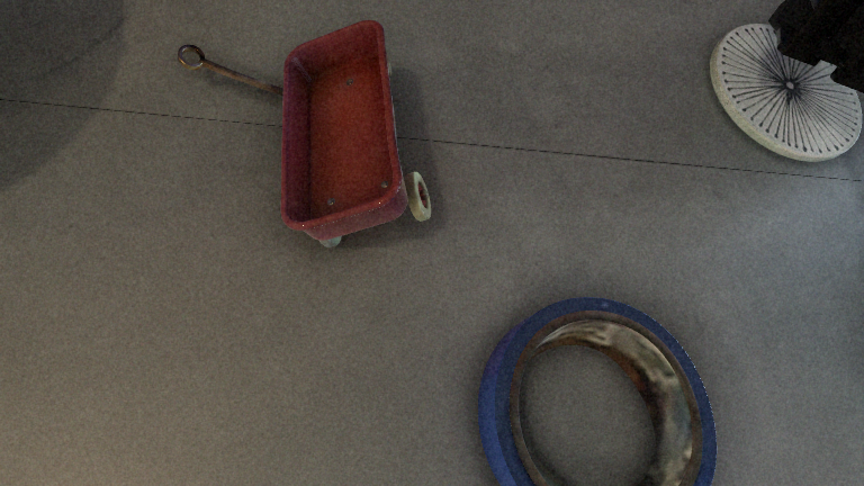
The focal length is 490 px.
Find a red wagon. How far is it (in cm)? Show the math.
Position in the image: (354, 165)
Opposite edges: (285, 60), (335, 245)
Apparent span = √((335 - 285)² + (245 - 60)²) = 192 px
Physical span ≈ 8.8 cm
Depth = focal length × physical span / apparent span = 490 × 8.8 / 192 = 22.5 cm
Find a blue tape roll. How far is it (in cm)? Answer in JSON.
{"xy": [669, 378], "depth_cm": 21.0}
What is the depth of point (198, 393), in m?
0.193
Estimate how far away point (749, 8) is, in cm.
34.4
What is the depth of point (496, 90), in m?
0.276
